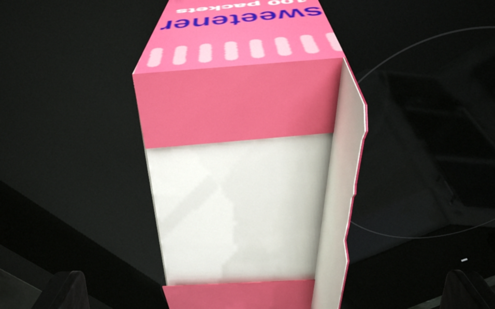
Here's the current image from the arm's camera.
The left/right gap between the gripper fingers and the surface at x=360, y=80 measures eight centimetres right.
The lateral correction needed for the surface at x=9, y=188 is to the left.
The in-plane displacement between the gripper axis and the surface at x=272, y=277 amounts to one centimetre right and four centimetres down.
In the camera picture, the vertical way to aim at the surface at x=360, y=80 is up.
